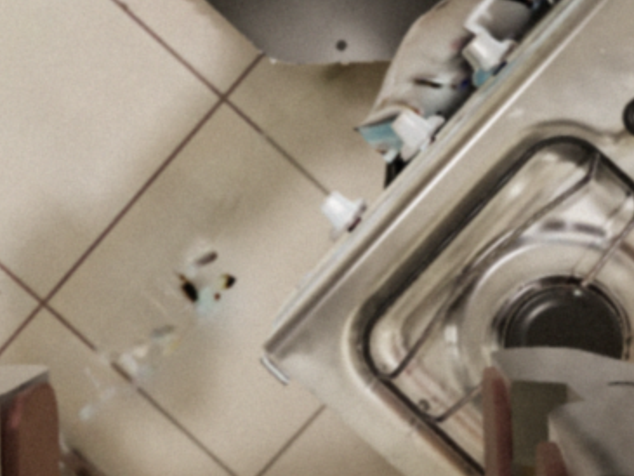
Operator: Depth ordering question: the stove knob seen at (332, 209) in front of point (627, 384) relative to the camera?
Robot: No
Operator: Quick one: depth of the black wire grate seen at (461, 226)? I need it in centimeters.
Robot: 48.3 cm
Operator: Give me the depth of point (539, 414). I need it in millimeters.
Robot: 148 mm
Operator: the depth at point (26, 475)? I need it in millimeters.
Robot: 161 mm
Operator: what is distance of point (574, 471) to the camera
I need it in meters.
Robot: 0.094 m
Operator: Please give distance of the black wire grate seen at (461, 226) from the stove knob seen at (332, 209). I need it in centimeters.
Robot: 8.6 cm
